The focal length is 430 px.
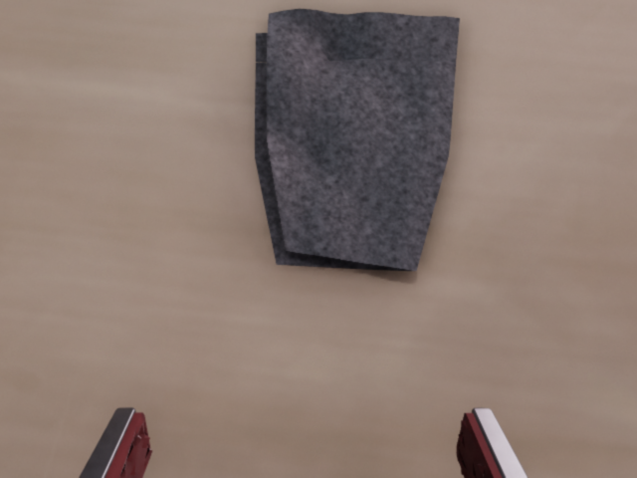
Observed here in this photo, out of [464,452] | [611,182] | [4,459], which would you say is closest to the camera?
[464,452]

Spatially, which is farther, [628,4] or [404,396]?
[628,4]

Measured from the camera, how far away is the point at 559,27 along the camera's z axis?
21.8 centimetres

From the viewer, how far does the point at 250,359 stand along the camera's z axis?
191 mm

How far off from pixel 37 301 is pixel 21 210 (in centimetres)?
4.4

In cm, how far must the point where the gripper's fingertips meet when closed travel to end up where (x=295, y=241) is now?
9.0

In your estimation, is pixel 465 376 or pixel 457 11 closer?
pixel 465 376

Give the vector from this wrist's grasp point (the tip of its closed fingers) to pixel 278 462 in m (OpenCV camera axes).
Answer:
(-0.013, 0.041, 0.062)

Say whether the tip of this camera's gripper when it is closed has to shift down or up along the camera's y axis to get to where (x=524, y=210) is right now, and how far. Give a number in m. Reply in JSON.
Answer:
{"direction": "up", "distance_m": 0.068}

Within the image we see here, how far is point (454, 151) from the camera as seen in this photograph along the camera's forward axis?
0.21 meters

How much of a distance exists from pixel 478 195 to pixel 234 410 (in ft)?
0.48

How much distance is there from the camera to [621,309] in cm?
19.8

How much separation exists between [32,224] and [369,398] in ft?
0.57

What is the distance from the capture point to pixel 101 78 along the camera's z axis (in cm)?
21.0

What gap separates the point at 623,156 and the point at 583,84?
0.130 feet

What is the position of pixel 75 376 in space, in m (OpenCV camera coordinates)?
(-0.108, 0.061, 0.188)

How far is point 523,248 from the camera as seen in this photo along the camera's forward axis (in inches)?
7.92

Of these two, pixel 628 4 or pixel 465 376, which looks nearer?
pixel 465 376

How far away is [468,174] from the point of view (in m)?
0.21

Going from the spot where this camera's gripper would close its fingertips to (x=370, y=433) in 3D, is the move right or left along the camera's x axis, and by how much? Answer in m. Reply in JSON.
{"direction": "right", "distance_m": 0.027}

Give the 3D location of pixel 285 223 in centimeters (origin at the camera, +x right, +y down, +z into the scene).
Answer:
(-1.5, -0.7, 19.4)

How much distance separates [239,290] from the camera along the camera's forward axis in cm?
19.6

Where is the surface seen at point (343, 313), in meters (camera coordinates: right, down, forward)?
(0.011, 0.033, 0.195)

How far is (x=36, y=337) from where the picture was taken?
0.626ft

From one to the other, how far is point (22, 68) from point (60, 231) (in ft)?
0.28

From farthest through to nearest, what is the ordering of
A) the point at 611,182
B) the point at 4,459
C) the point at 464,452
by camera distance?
the point at 611,182
the point at 4,459
the point at 464,452
